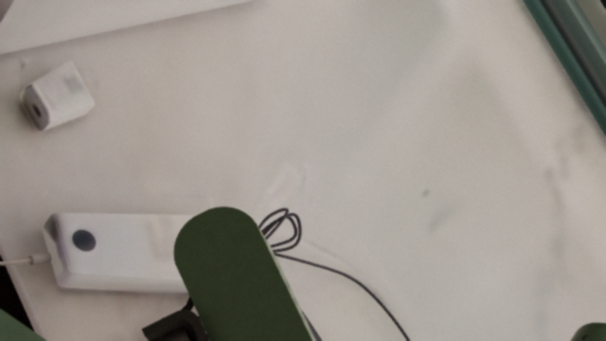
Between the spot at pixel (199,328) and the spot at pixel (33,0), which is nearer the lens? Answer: The spot at pixel (199,328) is nearer.
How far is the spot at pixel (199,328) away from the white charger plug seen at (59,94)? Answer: approx 2.7 feet
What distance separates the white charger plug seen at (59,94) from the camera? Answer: About 5.3 feet.
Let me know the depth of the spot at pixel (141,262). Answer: 5.1 feet, roughly.
